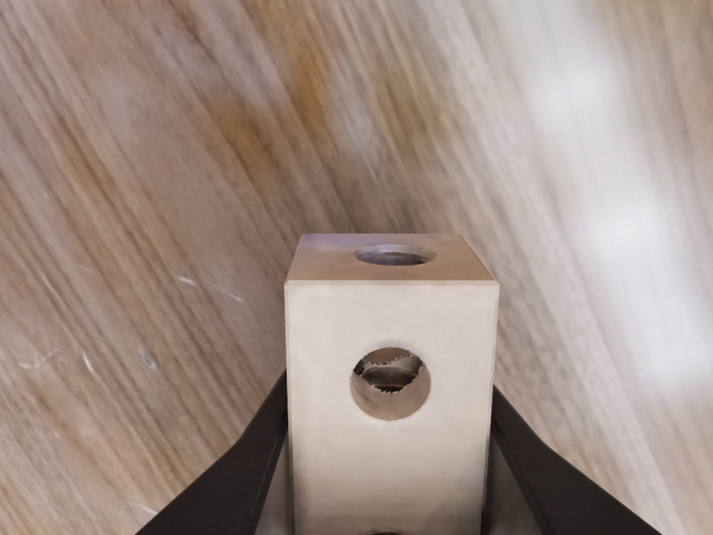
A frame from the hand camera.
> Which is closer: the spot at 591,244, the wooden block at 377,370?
wooden block at 377,370
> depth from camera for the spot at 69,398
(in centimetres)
23.9
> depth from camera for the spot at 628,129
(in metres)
0.177
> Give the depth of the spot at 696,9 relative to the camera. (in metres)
0.166
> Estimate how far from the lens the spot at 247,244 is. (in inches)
8.2
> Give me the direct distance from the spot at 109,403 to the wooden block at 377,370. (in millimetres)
160
